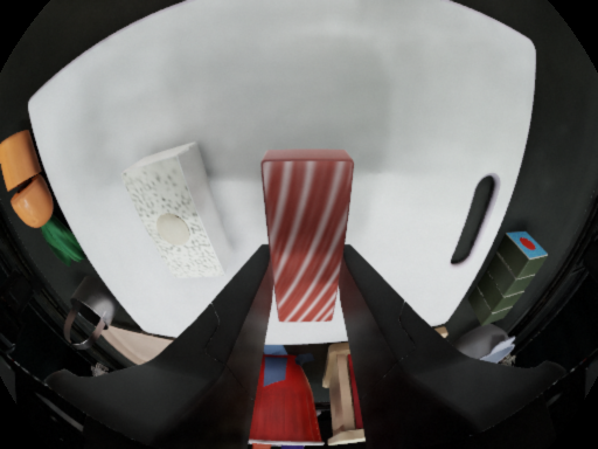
**Question:** What distance separates the dark green block at <516, 249> from the red striped block at <299, 274> in centimetres? No need to be exact. Say it as you would aloud.
**Answer:** nineteen centimetres

**Question:** I need to know which is nearer the camera, the white speckled block at <196, 234> or the red striped block at <299, 274>.
**Answer:** the red striped block

**Question:** width check, the red striped block at <299, 274> vs 3.6 centimetres: is it wider
(yes/no)
**Answer:** no

**Question:** Find the depth of the steel biscuit cutter. Measure in centimetres. No need to be exact. Say it as you would aloud.
**Answer:** seventeen centimetres

